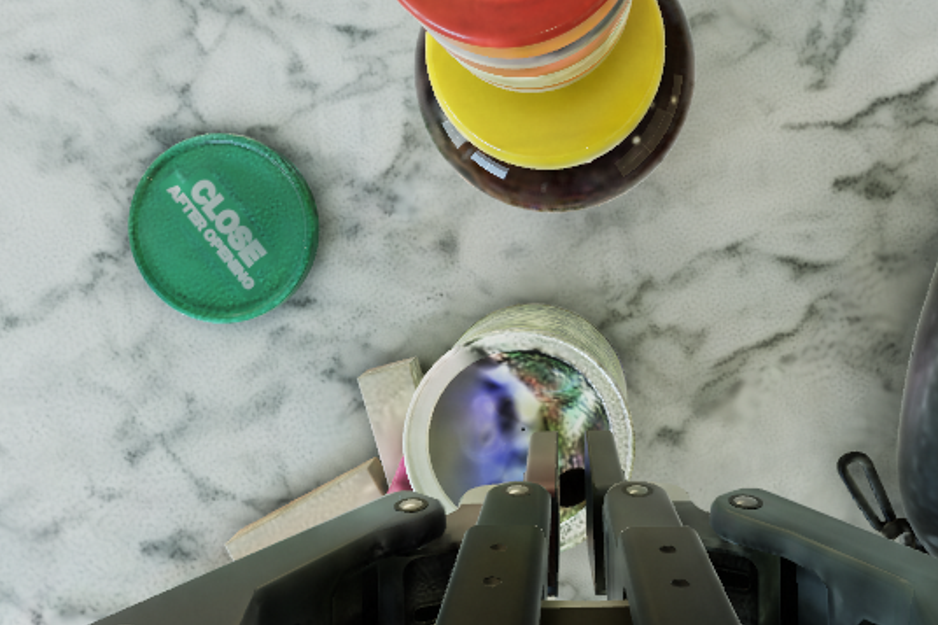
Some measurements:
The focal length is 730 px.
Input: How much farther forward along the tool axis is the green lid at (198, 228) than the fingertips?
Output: Around 15.6cm to go.
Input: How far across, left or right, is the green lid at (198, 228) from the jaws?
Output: Close to 16.6cm to the left.
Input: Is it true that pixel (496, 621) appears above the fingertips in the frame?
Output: No.
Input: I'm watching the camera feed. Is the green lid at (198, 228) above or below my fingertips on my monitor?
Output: In the image, the green lid at (198, 228) is above the fingertips.
